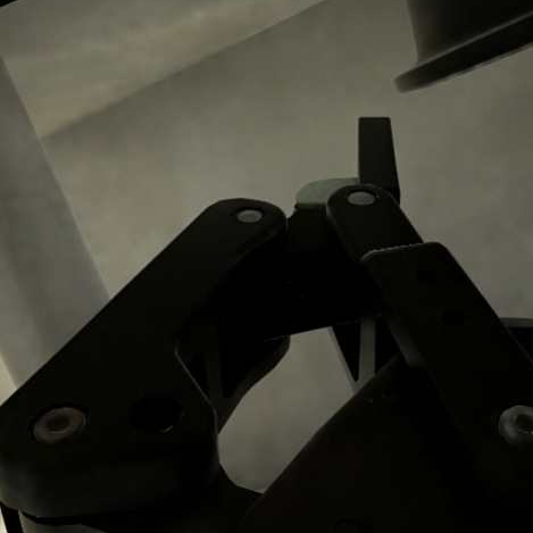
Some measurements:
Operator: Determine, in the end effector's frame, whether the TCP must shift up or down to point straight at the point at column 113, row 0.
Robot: up
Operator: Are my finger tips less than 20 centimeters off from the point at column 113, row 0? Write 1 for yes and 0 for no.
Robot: 1
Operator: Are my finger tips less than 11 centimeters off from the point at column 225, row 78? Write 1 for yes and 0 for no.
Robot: 0
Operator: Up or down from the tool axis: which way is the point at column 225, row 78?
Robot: down
